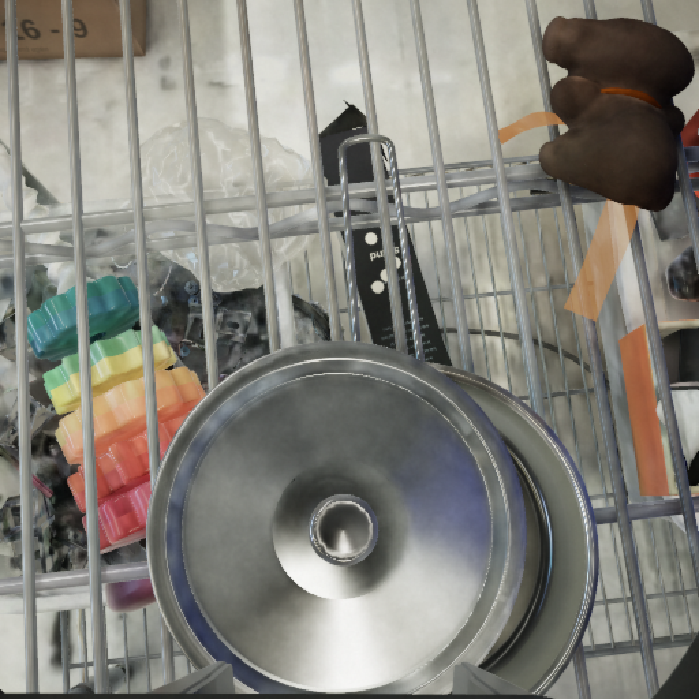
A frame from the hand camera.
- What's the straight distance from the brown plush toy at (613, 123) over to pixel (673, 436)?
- Roughly 98 millimeters in a straight line.
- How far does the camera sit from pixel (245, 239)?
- I'd say 285 millimeters.
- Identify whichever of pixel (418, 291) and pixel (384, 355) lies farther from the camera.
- Pixel (418, 291), by depth.
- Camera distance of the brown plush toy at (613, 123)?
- Depth: 243 millimeters.
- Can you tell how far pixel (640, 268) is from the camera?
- About 255 millimeters from the camera.
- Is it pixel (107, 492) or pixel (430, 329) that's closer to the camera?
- Pixel (107, 492) is nearer the lens.
